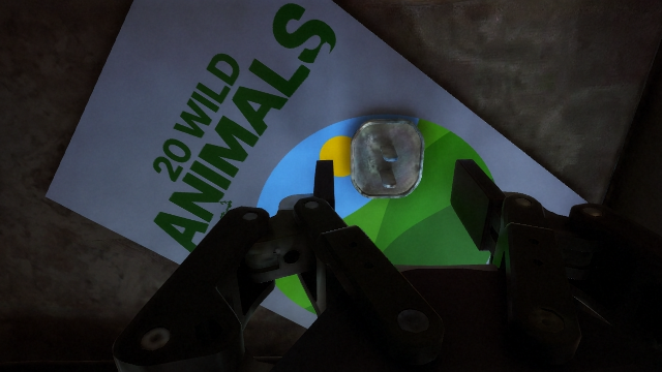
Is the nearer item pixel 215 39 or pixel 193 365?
pixel 193 365

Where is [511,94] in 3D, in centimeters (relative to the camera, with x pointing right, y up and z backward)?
(8.2, 4.2, -18.2)

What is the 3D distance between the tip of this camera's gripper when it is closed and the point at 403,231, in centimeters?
4.6

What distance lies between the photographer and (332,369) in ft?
0.238

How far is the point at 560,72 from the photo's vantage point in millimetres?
178

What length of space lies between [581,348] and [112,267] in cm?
22.4

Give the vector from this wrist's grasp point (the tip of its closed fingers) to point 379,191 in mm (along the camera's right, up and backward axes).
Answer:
(-3, -7, -22)

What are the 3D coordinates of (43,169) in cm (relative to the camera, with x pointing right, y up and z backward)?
(-14.1, 0.8, -19.5)

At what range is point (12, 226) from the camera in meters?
0.209

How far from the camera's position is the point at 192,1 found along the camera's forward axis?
0.522 feet

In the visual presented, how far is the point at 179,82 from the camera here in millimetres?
173

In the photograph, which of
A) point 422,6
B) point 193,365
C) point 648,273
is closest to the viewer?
point 193,365

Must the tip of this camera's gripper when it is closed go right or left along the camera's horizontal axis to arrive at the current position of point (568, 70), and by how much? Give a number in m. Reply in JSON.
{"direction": "right", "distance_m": 0.079}

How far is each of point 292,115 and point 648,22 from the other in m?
0.157

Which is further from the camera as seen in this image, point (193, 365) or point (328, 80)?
point (328, 80)

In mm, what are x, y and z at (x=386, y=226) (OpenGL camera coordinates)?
(29, -21, -206)

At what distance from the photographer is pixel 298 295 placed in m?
0.225

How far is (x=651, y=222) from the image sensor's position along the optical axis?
0.176m

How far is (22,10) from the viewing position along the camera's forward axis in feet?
0.539

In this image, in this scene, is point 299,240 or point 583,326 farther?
point 299,240

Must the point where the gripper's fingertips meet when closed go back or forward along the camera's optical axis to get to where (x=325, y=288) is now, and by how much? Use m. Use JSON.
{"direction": "back", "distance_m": 0.068}

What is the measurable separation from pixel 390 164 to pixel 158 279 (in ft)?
0.477

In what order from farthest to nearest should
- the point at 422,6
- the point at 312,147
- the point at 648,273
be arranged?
1. the point at 312,147
2. the point at 422,6
3. the point at 648,273

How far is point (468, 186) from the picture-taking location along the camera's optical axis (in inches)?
5.99

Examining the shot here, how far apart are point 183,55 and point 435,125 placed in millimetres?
115

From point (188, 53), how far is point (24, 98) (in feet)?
0.267

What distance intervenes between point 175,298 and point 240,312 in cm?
2.6
